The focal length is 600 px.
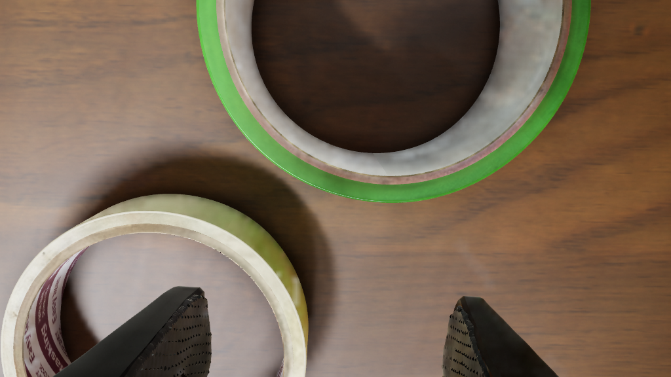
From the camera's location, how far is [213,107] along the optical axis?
0.186 meters

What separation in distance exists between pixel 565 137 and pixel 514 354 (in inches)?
5.30

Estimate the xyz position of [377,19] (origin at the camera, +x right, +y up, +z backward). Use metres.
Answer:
(0.013, 0.052, -0.182)

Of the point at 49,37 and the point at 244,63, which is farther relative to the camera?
the point at 49,37

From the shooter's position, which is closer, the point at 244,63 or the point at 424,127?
the point at 244,63

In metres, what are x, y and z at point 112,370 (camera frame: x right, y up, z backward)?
(-0.024, -0.020, -0.064)

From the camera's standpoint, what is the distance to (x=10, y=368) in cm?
17.4

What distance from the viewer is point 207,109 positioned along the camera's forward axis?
18.6 centimetres

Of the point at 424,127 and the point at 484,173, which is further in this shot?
the point at 424,127

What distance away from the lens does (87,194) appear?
0.190 meters

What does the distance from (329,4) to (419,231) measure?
7.7 cm

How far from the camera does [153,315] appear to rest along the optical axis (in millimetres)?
79

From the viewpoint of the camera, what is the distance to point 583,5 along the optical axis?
13.5cm

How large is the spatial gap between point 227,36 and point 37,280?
92 millimetres

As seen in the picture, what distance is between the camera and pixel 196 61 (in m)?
0.184

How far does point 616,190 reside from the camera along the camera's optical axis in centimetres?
19.3

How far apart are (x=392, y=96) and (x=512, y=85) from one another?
40 millimetres
